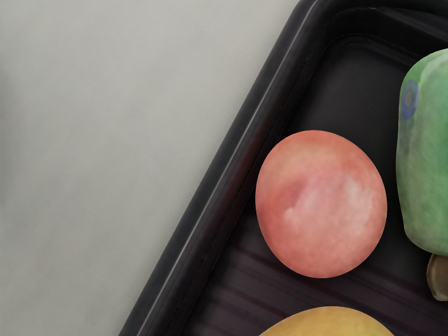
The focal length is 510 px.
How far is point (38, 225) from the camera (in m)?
0.23
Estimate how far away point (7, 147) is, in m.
0.23
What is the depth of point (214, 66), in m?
0.24
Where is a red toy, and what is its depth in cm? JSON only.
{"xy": [305, 170], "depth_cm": 18.4}
